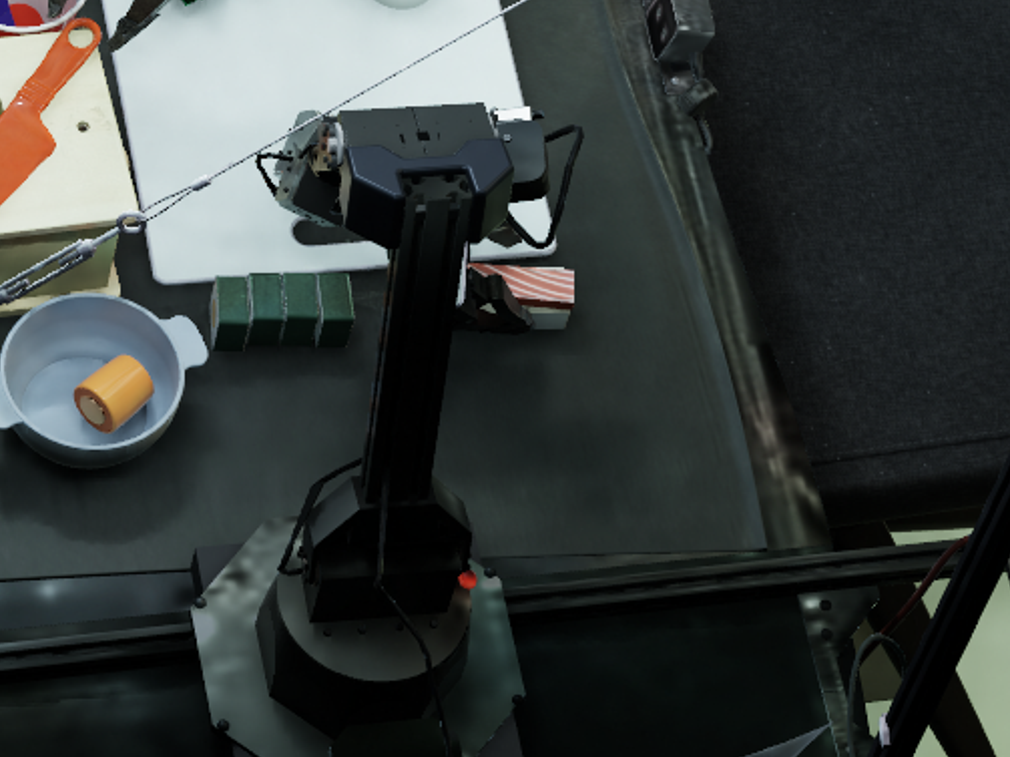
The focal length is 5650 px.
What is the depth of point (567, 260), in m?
3.86
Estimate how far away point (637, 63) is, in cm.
395.9
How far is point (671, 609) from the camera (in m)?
3.73
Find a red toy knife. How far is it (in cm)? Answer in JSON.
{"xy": [13, 149], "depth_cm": 367.9}
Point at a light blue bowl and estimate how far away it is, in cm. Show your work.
Location: (65, 344)
Edge pixels: (12, 327), (171, 419)
Size in the image = √((171 − 12)² + (419 − 327)²) = 184 px
Real size ≈ 12.1 cm
Distance from the camera = focal length × real size ÷ size in the image = 5650 × 12.1 ÷ 184 = 371.5 cm
